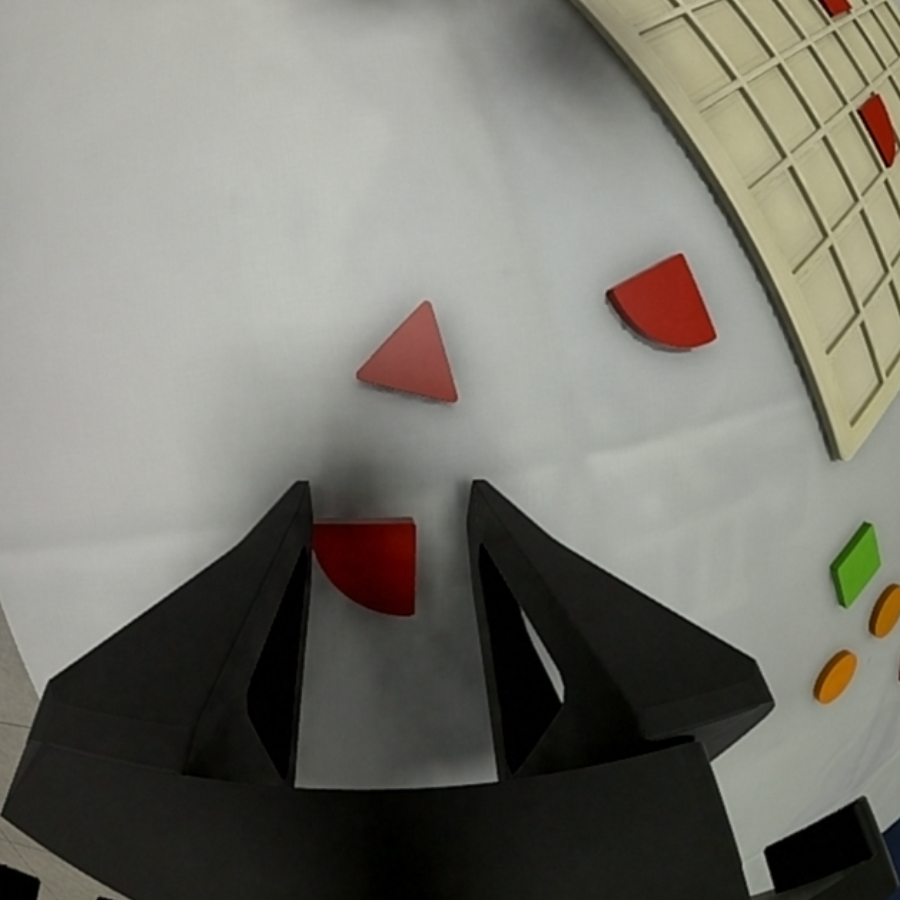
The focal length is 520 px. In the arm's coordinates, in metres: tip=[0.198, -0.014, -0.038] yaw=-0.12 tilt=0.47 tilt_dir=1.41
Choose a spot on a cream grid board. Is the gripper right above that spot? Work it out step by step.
Cream grid board: pixel (780, 130)
Going straight down, the gripper lands at: (388, 491)
Offset right in the image ≈ 0.129 m
Offset up in the image ≈ 0.111 m
Image right, in the arm's axes = (cos(yaw), sin(yaw)) = (cos(-0.12), sin(-0.12)) = (0.993, -0.120)
Image up, in the arm's axes = (-sin(yaw), cos(yaw)) = (0.120, 0.993)
Move = offset right × image right + offset up × image up = 0.129 × (0.993, -0.120) + 0.111 × (0.120, 0.993) = (0.141, 0.095) m
New position = tip + move = (0.198, -0.014) + (0.141, 0.095) = (0.339, 0.081) m
Distance to move = √(0.141² + 0.095²) = 0.170 m
Lined up (within 0.02 m)? 0.170 ≥ 0.02, so no
